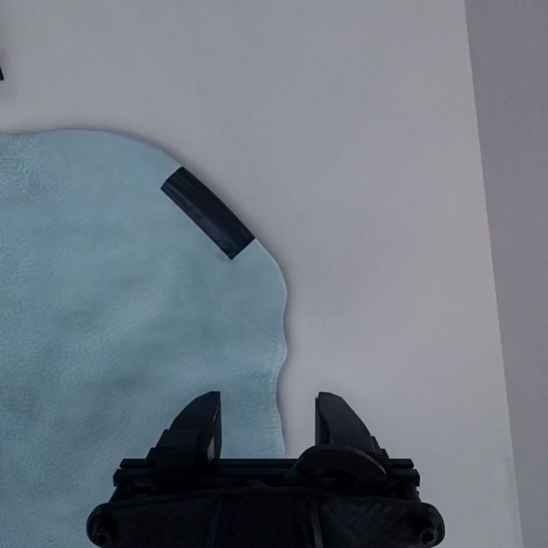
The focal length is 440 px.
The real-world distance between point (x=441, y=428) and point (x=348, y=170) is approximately 5.5 inches.
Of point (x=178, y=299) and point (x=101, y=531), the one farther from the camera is point (x=178, y=299).
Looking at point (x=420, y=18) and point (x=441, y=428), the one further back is point (x=441, y=428).
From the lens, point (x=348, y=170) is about 8.1 inches away.
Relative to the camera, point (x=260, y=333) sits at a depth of 8.1 inches.
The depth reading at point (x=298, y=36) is 7.7 inches.
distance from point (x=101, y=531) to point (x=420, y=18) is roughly 9.0 inches
